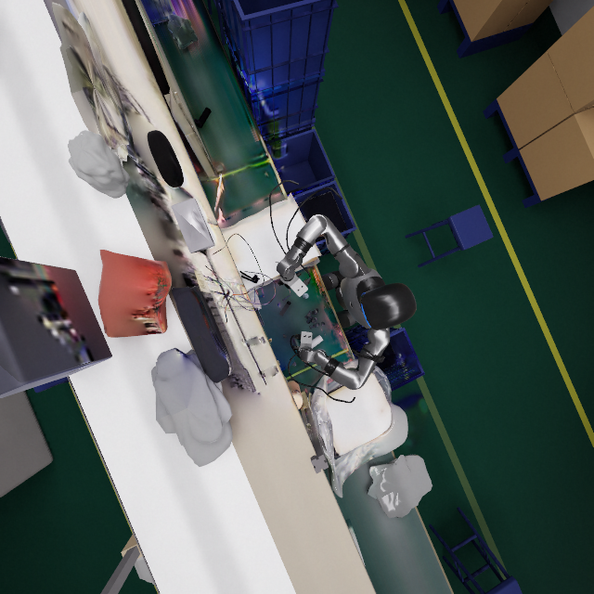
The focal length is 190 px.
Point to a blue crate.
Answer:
[399, 338]

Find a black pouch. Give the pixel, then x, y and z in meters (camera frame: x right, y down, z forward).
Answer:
[204,344], at (-0.228, 0.118, 0.480)

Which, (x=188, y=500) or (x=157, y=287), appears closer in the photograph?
(x=157, y=287)

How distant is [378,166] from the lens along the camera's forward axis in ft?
6.174

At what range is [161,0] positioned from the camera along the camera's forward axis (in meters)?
0.923

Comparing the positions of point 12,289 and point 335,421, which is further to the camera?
point 335,421

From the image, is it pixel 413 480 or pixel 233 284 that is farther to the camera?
pixel 413 480

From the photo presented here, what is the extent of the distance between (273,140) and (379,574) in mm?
2505

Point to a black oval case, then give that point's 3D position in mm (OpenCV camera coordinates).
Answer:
(164, 151), at (-358, -394, 527)

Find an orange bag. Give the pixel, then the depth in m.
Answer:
(135, 298), 0.461 m

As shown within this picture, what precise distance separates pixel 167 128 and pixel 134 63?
21.0 cm

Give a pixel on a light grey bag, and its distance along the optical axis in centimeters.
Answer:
(211,436), 45.9 centimeters

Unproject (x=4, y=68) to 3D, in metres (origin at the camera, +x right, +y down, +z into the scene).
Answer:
(-0.789, -0.616, 0.524)

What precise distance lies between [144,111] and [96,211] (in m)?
0.311

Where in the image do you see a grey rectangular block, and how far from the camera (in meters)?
(200, 236), 0.539 meters

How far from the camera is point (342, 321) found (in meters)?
1.097

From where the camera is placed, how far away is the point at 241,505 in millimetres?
519

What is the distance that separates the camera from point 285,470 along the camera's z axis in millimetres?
529

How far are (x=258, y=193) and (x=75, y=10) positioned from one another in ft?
2.182

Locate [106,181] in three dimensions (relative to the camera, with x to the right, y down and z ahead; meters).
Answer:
(-0.462, -0.280, 0.472)

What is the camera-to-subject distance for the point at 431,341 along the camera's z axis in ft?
6.068

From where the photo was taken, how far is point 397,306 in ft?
1.564

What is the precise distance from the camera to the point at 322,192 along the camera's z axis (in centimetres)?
133.8
